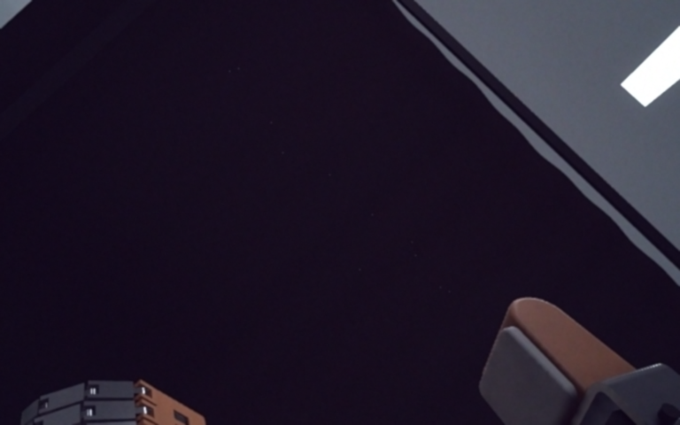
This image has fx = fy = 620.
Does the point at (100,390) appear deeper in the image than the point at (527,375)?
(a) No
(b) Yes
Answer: b
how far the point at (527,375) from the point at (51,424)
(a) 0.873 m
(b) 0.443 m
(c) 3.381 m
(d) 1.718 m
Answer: a
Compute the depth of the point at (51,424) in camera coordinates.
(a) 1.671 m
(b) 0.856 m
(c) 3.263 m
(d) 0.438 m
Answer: b
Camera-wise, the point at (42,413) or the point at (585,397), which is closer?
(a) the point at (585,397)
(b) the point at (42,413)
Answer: a
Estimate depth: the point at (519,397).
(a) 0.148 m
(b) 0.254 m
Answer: a
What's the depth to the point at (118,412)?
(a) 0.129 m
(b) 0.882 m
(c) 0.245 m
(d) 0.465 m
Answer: b
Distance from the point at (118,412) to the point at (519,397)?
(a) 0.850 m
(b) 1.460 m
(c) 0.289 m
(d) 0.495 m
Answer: a
